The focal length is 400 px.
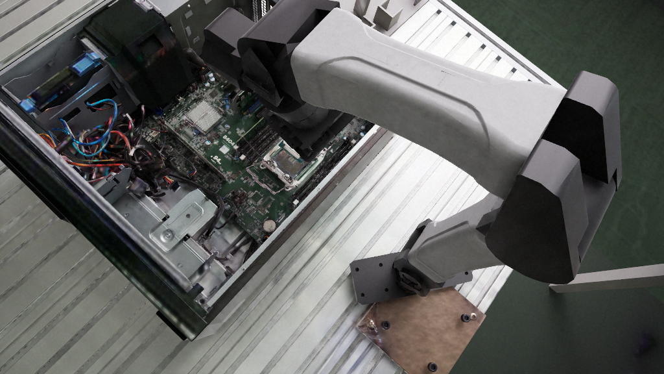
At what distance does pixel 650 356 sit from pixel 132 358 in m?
1.852

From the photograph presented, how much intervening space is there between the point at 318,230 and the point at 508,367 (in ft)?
3.880

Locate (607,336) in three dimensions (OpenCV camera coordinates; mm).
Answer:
(1071, 581, 1543)

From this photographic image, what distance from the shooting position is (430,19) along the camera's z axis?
2.797ft

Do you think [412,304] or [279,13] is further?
[412,304]

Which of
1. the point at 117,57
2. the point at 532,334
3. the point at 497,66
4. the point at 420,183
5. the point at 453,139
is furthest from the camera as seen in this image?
the point at 532,334

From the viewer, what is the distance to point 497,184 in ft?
0.846

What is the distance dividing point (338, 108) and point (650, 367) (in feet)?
6.164

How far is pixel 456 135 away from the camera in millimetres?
258

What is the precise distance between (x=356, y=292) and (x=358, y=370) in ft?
0.386

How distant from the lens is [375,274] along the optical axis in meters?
0.637

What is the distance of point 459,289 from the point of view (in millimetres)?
673

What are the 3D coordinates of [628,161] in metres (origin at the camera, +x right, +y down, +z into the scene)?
(1.344, -0.116, 1.802)

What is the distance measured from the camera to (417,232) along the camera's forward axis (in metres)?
0.546

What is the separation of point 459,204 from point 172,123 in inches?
20.70

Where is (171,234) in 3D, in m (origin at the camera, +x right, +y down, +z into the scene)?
(-0.216, 0.064, 0.534)

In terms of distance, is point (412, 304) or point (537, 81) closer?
point (412, 304)

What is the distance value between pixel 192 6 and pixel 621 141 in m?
1.980

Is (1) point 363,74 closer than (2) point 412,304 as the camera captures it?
Yes

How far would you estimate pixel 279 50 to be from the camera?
1.016ft

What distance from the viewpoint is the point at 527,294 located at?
5.089ft

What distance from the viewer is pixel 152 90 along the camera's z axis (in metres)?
0.605

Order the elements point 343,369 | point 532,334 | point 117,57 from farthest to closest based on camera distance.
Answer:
point 532,334 > point 343,369 > point 117,57
